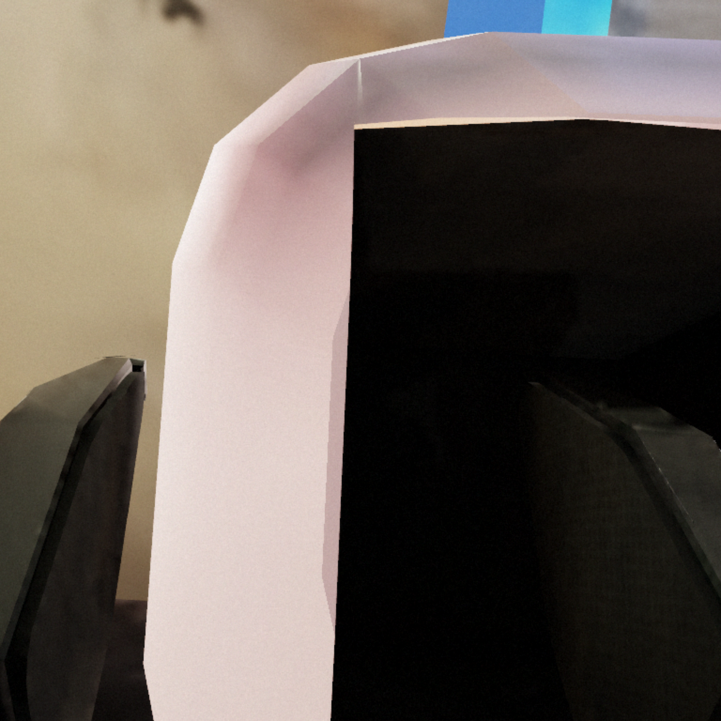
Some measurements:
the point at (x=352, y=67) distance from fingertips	4 centimeters
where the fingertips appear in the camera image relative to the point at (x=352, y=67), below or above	below
